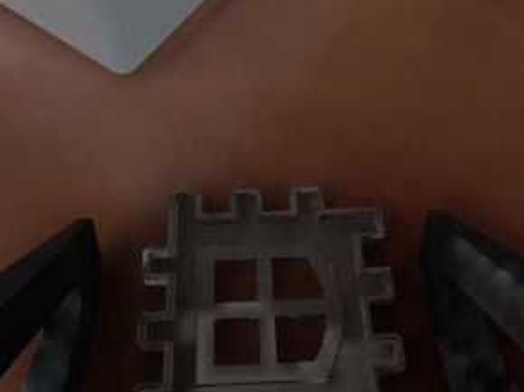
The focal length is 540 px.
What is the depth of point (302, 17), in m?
0.159
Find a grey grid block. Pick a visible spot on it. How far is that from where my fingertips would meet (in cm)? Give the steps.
Where the fingertips would meet: at (261, 235), depth ~ 11.9 cm
Grey grid block: at (291, 391), depth ~ 10.9 cm
Forward = object depth - fingertip depth = 10.9 - 11.9 = -1.0 cm
Right of the fingertips ~ 0.6 cm
Down from the fingertips ~ 3.0 cm
Distance = sqrt(forward**2 + right**2 + down**2) = sqrt((-1.0)**2 + 0.6**2 + 3.0**2) = 3.2 cm
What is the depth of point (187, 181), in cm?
13.4
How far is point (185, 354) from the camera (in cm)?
11.2
